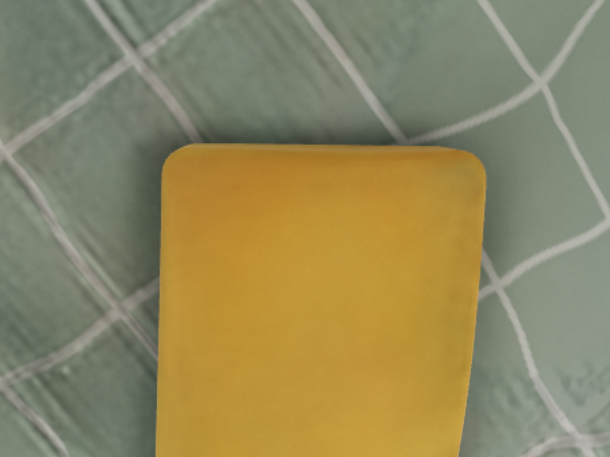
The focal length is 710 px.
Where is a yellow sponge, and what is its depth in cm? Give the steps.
Position in the image: (363, 325)
Edge pixels: (158, 355), (471, 362)
Size in pixels = √((471 − 158)² + (362 − 355)²) = 313 px
True size ≈ 6.4 cm
Depth = focal length × true size ÷ size in pixels = 710 × 6.4 ÷ 313 = 14.5 cm
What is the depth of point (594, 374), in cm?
16.8
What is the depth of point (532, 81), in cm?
16.2
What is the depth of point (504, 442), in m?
0.169
